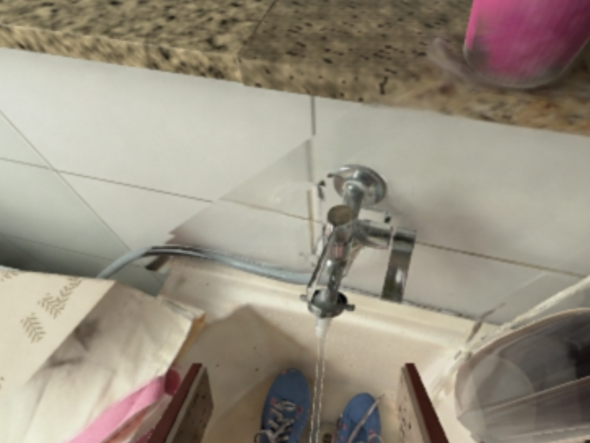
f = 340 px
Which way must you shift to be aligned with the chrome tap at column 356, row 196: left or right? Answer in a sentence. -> Aligning the TCP with the chrome tap at column 356, row 196 requires a shift to the right.
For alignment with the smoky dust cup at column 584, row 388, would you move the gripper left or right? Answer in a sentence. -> From the hand's current position, the smoky dust cup at column 584, row 388 is to the right.
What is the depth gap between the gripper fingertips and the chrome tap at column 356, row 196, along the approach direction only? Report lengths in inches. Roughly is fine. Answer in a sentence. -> The approach-axis offset between the TCP and the chrome tap at column 356, row 196 is 7 in.
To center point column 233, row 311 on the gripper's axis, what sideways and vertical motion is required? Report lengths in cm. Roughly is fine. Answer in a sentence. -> To center point column 233, row 311 on the tool axis, the gripper moves 12 cm to the left and 18 cm down.
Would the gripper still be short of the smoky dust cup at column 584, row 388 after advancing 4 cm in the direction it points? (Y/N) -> Y
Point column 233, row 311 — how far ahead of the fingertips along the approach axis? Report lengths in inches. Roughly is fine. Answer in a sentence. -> Counting only the direction the gripper points, point column 233, row 311 is ahead of the jaw tips by 13 in.
